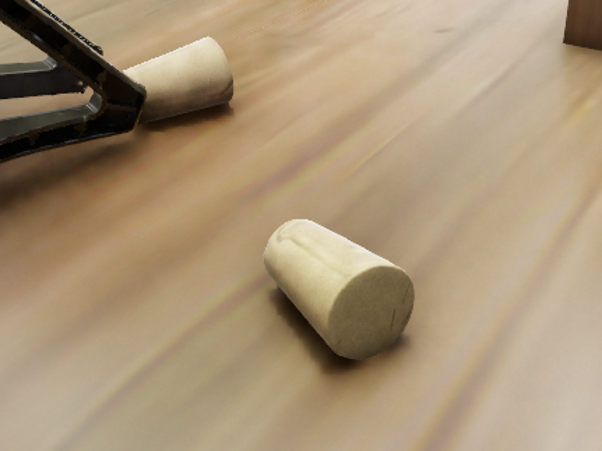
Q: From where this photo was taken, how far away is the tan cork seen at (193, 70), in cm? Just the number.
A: 26.3
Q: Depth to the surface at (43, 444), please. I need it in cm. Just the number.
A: 15.9
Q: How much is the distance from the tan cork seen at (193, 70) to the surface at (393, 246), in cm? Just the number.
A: 9.2
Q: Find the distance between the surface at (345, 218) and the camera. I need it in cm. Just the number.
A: 22.0
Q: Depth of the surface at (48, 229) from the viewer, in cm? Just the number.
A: 21.9
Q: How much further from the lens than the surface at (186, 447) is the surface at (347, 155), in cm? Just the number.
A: 9.0
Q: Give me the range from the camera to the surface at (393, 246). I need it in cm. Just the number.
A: 20.9
